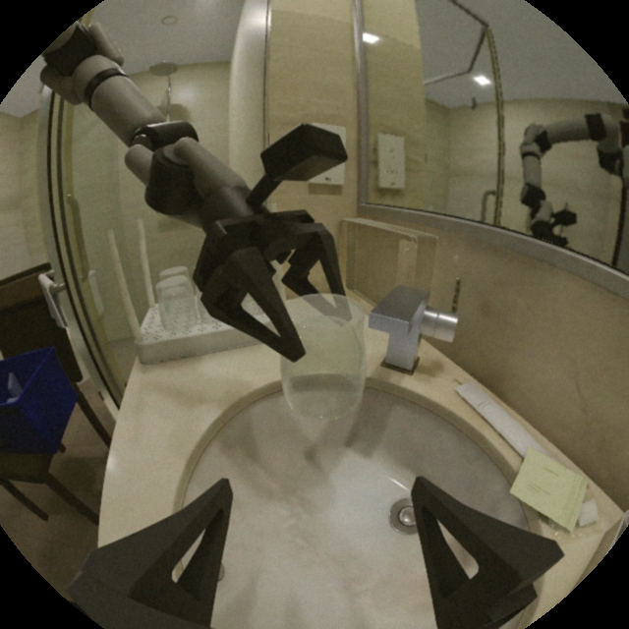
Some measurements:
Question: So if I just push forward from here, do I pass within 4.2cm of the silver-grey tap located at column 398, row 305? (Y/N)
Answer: N.

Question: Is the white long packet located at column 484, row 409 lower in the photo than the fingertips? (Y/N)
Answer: N.

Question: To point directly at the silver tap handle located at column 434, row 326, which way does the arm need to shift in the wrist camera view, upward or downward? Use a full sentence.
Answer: In this camera frame, the fingers aim at the silver tap handle once they move up.

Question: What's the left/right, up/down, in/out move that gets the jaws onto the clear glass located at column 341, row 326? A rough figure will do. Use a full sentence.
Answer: The move that takes the tool tip to the clear glass located at column 341, row 326, in its own frame, is 1cm to the right, 6cm up and 8cm forward.

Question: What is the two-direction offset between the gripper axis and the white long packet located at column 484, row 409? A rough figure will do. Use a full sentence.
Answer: To center the white long packet located at column 484, row 409 on the tool axis, the gripper moves 22cm to the right and 8cm down.

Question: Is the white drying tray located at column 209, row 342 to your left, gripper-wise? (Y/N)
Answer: Y.

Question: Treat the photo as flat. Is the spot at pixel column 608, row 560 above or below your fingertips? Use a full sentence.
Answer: In the photo, the spot at pixel column 608, row 560 is below the fingertips.

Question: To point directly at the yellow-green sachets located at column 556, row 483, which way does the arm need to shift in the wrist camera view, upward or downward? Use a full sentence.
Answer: To be aimed dead at the yellow-green sachets located at column 556, row 483, I should move in my camera view down.

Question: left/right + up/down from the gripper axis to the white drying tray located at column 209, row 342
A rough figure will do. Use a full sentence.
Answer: Aligning the claw with the white drying tray located at column 209, row 342 in gripper coordinates takes 18cm to the left and 4cm down.

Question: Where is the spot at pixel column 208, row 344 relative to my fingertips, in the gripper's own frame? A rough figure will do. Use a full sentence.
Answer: In the end effector's own frame, reaching the spot at pixel column 208, row 344 takes a move of 18cm to the left, 4cm down and 32cm forward.

